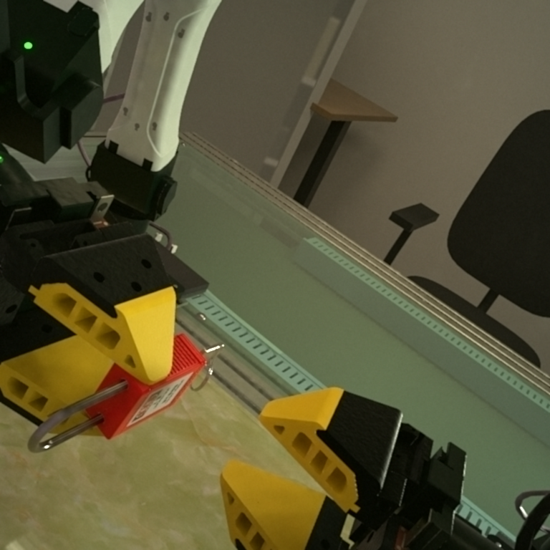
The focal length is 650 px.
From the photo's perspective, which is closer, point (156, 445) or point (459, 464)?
point (459, 464)

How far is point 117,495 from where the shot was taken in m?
0.496

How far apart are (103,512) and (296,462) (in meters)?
0.202

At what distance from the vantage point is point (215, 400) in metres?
0.643

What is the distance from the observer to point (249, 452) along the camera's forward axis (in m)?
0.601

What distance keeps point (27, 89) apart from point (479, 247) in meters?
1.849

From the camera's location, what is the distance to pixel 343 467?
0.294 metres

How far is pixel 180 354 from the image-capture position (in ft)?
1.011

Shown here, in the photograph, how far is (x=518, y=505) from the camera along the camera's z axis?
2.073 ft

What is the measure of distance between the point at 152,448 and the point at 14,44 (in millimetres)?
338

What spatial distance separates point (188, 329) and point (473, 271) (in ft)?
4.912

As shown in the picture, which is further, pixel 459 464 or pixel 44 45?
pixel 44 45

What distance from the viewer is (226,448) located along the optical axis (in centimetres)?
59.2

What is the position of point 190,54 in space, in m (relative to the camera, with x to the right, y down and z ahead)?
(-0.078, -0.205, 0.604)

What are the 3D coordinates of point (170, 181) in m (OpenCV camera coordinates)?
(-0.112, -0.100, 0.696)

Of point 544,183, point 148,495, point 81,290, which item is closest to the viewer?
point 81,290

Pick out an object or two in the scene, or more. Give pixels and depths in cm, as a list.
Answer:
- red padlock (109, 414): 29.3 cm
- grey key (209, 355): 34.4 cm

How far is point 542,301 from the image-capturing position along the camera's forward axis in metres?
1.969
